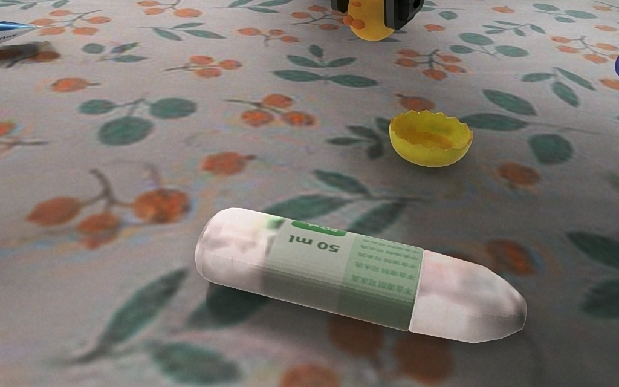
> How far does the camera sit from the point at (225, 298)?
21cm.
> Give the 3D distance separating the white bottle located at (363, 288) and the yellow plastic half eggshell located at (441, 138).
16cm.
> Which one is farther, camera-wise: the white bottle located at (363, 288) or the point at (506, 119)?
The point at (506, 119).
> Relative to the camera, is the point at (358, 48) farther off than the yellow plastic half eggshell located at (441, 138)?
Yes.
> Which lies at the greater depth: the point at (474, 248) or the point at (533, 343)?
The point at (474, 248).
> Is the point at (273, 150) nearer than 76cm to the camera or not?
Yes.
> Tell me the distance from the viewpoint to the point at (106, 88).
37cm.
